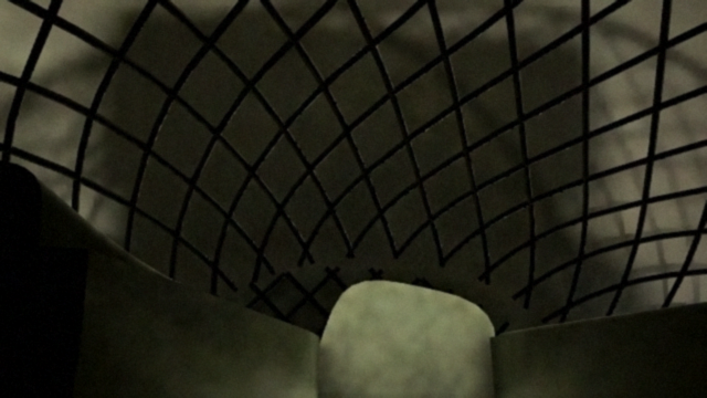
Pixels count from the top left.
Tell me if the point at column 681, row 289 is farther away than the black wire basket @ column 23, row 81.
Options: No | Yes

Yes

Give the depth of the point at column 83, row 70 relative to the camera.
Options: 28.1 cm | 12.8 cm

12.8 cm

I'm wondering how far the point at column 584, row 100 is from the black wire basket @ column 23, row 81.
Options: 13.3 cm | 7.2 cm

7.2 cm

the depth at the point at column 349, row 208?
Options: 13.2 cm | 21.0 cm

13.2 cm

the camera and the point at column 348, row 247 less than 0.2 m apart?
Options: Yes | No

Yes

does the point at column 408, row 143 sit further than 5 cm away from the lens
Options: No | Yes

Yes

